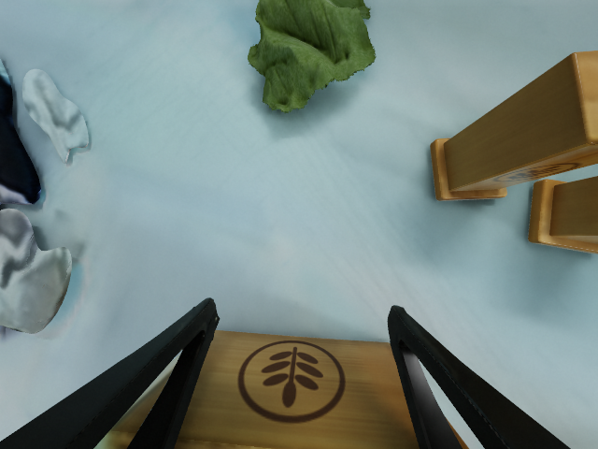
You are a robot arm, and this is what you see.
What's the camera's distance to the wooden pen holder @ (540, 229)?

Approx. 143 mm

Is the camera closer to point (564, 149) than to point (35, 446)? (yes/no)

No

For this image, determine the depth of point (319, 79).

Approx. 137 mm

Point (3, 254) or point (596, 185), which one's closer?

Point (596, 185)

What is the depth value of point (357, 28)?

Approx. 138 mm

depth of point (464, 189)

Approx. 143 mm

